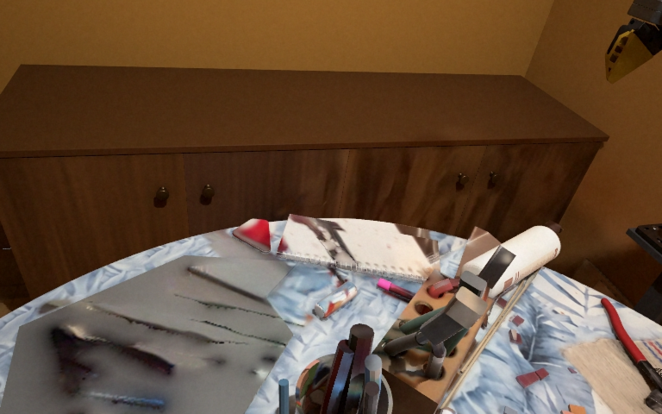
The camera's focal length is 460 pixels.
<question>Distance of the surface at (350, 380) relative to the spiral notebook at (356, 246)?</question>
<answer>Approx. 0.33 m</answer>
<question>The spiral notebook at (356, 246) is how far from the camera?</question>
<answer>Approx. 0.74 m</answer>
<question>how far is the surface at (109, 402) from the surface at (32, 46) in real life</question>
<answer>Approx. 1.24 m</answer>
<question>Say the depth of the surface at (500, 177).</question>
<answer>Approx. 1.40 m</answer>
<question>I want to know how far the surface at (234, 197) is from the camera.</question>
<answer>Approx. 1.23 m</answer>
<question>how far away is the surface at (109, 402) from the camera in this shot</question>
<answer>Approx. 0.49 m</answer>
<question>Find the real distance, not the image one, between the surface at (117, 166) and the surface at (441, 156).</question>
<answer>Approx. 0.86 m</answer>
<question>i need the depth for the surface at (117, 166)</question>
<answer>Approx. 1.08 m</answer>
